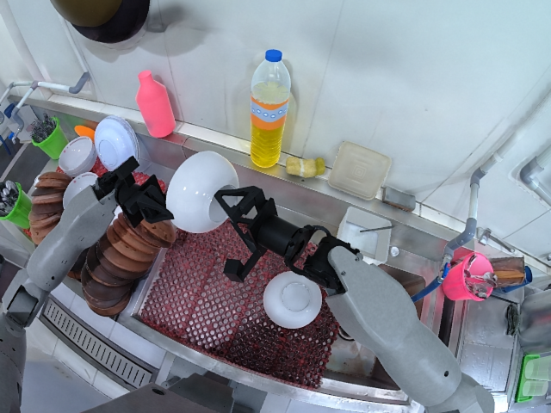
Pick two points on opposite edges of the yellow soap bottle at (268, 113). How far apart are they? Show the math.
Physical size ~ 8.0 cm
Edges: (250, 112), (286, 115)
Apparent size = sqrt((286 - 250)**2 + (115 - 112)**2) = 36 px
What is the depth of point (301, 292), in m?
0.66
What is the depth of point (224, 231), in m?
0.79
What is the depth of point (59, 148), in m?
0.83
